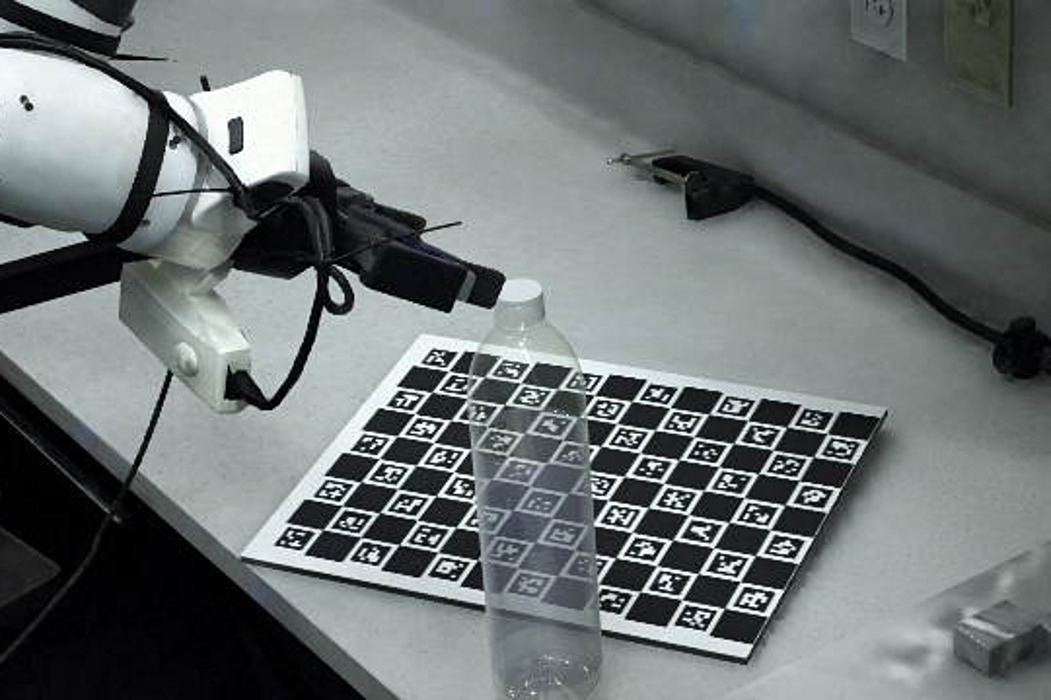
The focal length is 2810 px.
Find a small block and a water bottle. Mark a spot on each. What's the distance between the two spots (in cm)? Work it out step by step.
Small block: pixel (987, 634), depth: about 178.2 cm
Water bottle: pixel (542, 553), depth: about 171.8 cm
Gap across the image: about 29.1 cm
Depth gap = 178.2 - 171.8 = 6.4 cm
Distance = sqrt(gap across the image^2 + depth gap^2) = sqrt(29.1^2 + 6.4^2) = 29.8 cm
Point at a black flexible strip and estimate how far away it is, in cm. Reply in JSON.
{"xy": [703, 203], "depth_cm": 236.4}
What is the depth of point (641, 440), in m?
2.03
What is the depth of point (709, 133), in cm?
242.6
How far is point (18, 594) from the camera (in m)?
2.07
